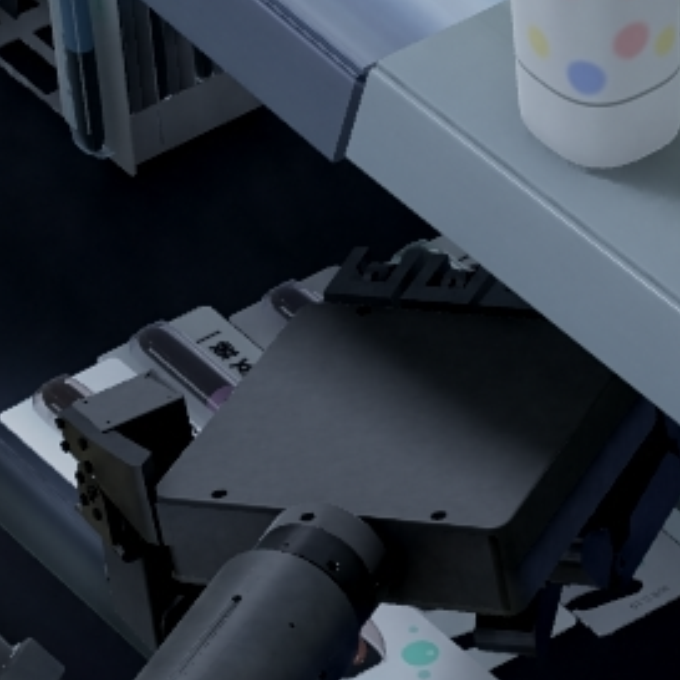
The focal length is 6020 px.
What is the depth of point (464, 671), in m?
2.053
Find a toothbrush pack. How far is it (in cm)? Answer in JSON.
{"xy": [668, 576], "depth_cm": 217.9}
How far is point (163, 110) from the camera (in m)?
2.379
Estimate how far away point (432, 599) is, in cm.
187.8
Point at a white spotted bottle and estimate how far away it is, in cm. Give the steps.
Pixel: (616, 66)
Endpoints: (513, 18), (679, 13)
Span in pixels = sqrt((679 - 513)**2 + (18 - 13)**2) = 166 px
Real span ~ 5.0 cm
Depth = focal length * real span / span in pixels = 6020 * 5.0 / 166 = 181.3 cm
